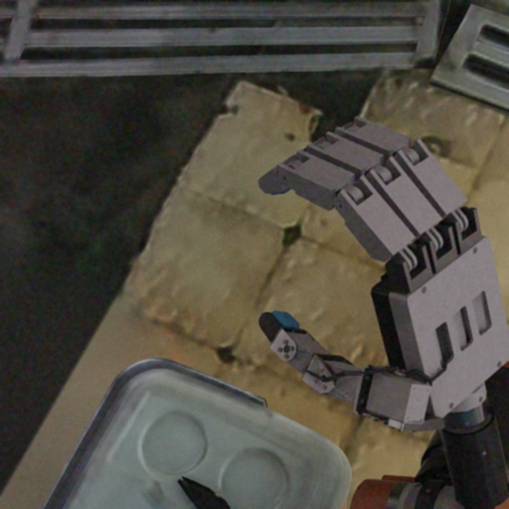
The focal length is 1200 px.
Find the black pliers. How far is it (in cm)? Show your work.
Location: (194, 494)
Edge pixels: (195, 506), (208, 488)
Span in the image = sqrt((208 - 195)^2 + (506 - 488)^2) = 22 px
Physical span ≈ 2.3 cm
Depth = focal length * physical span / span in the image = 1200 * 2.3 / 22 = 125.5 cm
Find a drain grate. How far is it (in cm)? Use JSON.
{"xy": [450, 83], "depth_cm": 263.0}
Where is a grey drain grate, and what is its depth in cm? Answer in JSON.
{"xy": [8, 50], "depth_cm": 274.8}
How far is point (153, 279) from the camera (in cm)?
250.7
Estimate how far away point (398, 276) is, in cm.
88.3
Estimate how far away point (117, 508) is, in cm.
129.5
